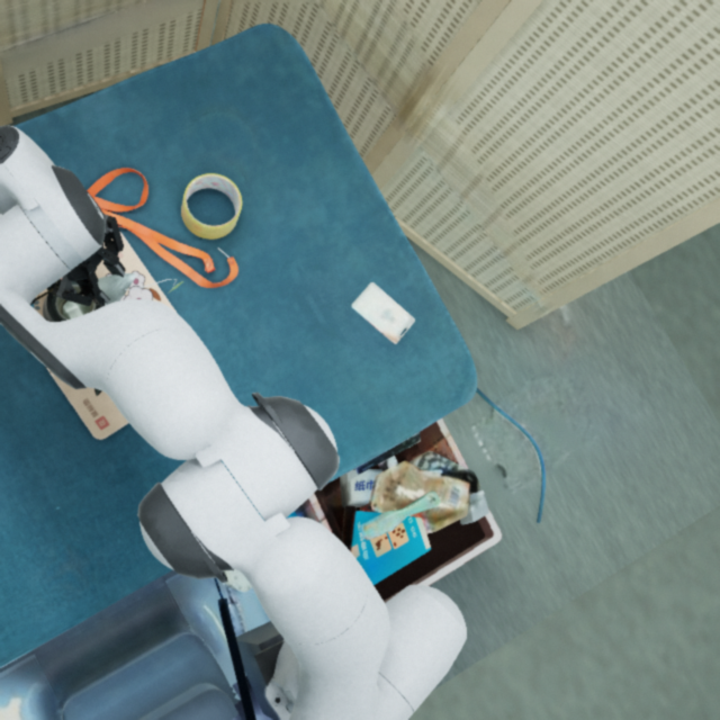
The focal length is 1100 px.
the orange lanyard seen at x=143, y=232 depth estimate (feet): 5.6
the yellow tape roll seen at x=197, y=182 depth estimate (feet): 5.6
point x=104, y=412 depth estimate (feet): 5.4
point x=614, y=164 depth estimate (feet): 6.2
